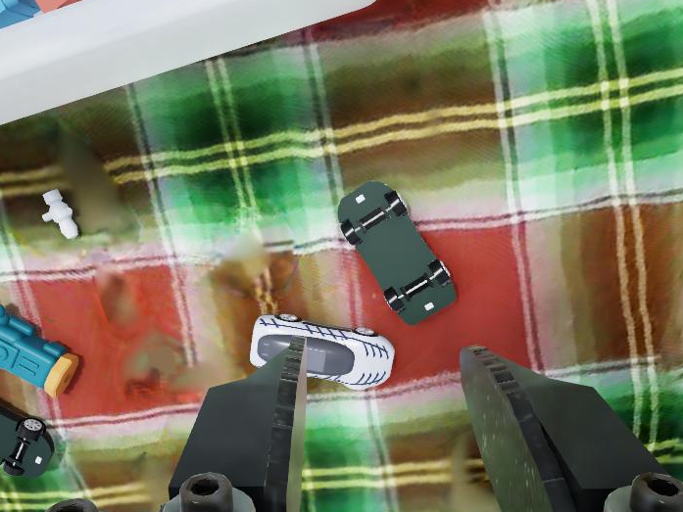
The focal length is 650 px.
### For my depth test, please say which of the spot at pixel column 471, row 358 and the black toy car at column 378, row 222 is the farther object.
The black toy car at column 378, row 222.

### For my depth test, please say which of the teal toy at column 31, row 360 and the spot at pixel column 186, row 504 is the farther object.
The teal toy at column 31, row 360.

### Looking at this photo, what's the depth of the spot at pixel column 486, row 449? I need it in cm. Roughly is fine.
The spot at pixel column 486, row 449 sits about 11cm away.

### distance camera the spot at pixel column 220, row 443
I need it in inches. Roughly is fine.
It's 3in away.

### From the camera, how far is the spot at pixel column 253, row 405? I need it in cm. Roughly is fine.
The camera is 9cm from the spot at pixel column 253, row 405.

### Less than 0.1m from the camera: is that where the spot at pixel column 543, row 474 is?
Yes

